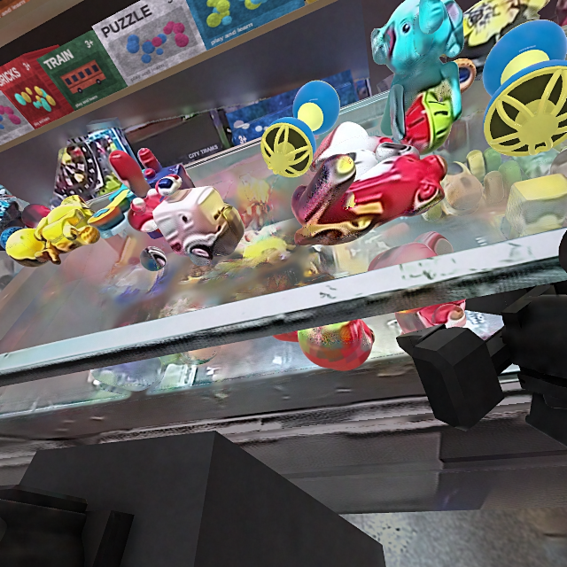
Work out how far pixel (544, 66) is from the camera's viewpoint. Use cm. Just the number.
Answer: 20.0
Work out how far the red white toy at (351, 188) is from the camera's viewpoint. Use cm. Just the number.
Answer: 22.3
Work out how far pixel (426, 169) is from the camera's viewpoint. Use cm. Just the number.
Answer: 21.3
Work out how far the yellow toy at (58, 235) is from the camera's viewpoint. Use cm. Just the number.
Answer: 37.9
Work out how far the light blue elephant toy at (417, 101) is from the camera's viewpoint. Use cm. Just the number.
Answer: 26.7
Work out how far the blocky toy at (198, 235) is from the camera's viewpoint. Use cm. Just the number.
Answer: 26.5
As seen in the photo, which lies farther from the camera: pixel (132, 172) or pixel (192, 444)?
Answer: pixel (132, 172)
